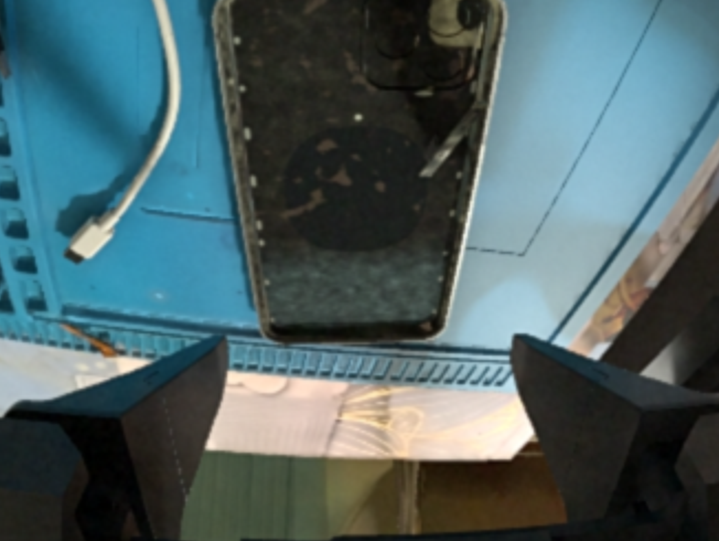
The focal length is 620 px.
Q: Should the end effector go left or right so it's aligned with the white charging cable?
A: Left
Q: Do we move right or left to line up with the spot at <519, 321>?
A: Right
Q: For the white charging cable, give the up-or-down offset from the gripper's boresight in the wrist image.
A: Up by 19 mm
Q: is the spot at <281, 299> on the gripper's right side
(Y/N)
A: N
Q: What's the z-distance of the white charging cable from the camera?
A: 199 mm
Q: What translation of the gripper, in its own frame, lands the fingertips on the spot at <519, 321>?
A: Right by 64 mm, down by 28 mm, forward by 57 mm
